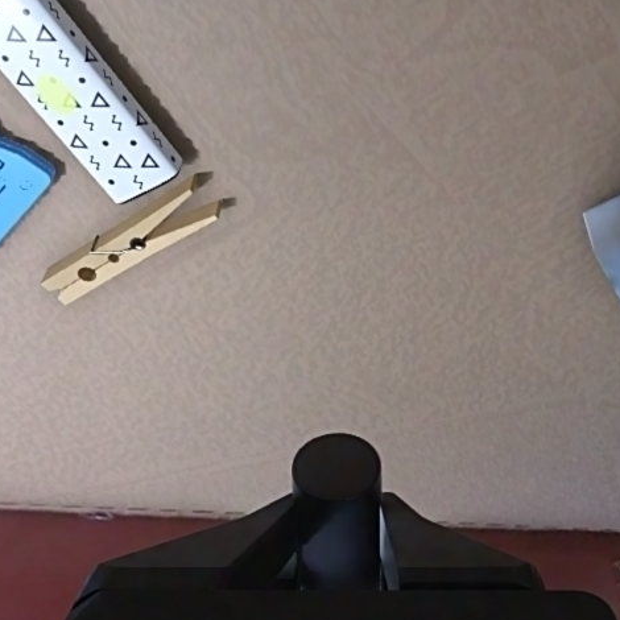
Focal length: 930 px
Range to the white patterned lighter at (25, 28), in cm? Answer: The white patterned lighter at (25, 28) sits about 24.5 cm away.
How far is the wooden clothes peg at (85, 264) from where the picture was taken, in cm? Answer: That's 29.9 cm.
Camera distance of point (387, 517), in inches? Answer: 6.7 in.
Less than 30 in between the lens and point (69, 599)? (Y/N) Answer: Y
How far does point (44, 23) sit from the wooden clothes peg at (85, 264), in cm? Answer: It's about 8.2 cm.
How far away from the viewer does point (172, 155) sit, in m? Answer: Somewhere near 0.273 m.
